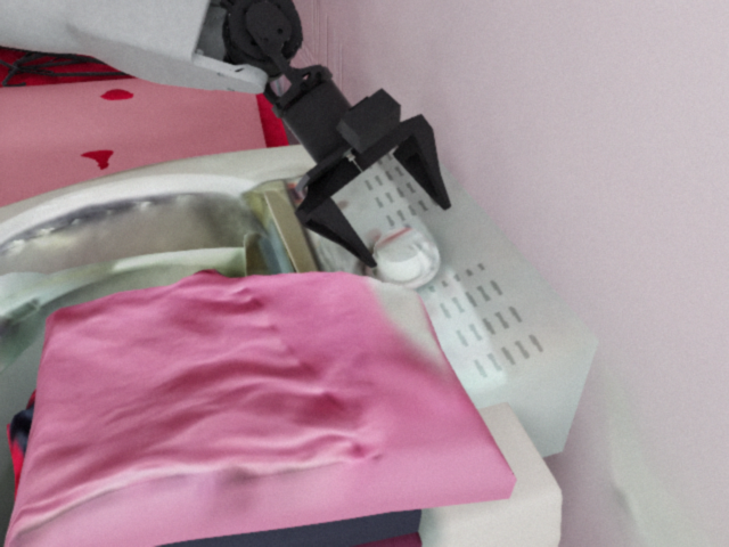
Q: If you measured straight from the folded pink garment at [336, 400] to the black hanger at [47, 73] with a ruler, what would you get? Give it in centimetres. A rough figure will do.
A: 110
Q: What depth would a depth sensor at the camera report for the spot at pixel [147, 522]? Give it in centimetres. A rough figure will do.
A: 37
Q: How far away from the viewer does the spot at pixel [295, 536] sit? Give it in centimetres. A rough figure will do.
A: 42
